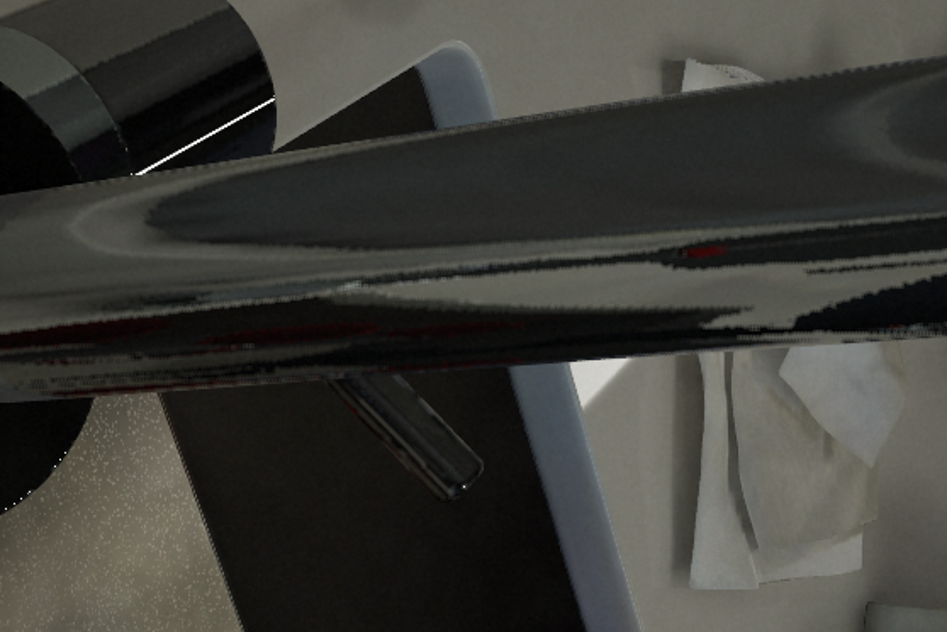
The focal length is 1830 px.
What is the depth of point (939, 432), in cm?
78.3
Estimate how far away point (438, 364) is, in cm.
16.8
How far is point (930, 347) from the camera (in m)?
0.78
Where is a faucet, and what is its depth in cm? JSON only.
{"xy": [834, 225], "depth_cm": 14.1}
